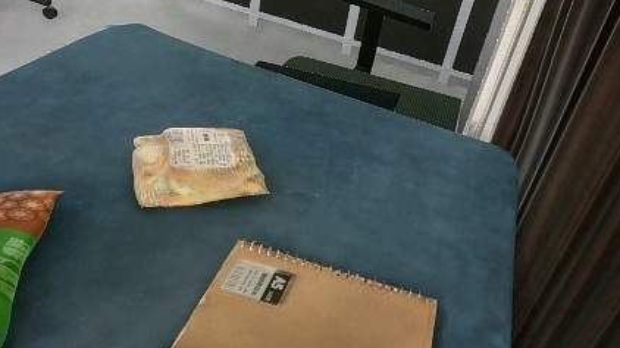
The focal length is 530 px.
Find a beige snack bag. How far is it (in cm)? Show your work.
Location: (197, 163)
Opposite edges: (133, 170), (255, 160)
Span in the image = sqrt((255 - 133)^2 + (170 - 160)^2) = 122 px
Real span ≈ 12.9 cm
Distance from the camera = focal length * real span / span in the image = 530 * 12.9 / 122 = 56.0 cm
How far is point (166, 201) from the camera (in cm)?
55.5
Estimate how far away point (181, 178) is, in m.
0.555
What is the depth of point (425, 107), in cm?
147.1
